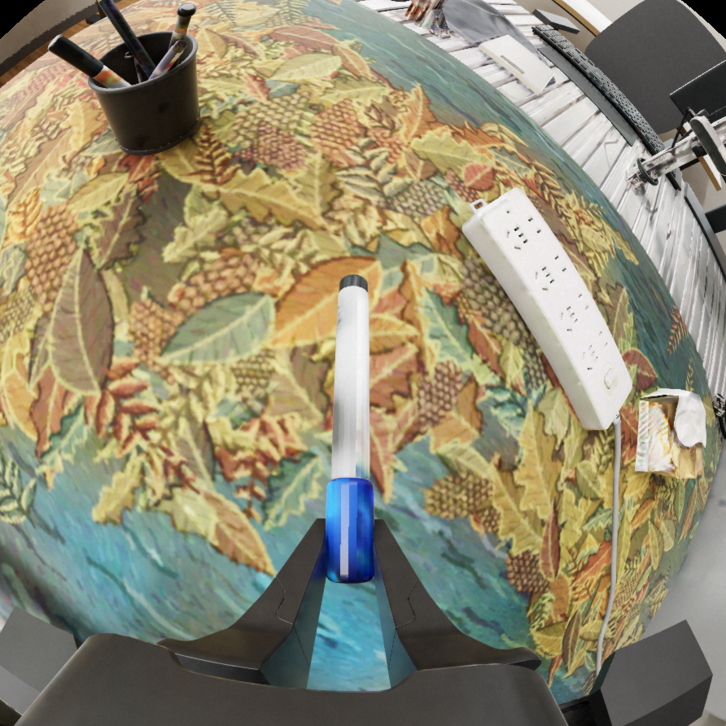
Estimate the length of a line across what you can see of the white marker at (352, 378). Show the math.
Actual span ~ 1.4 cm
Opposite edges: (334, 378), (369, 378)
Apparent span = 369 - 334 = 35 px
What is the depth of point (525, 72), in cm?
31.4
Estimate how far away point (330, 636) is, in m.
0.23
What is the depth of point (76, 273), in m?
0.19
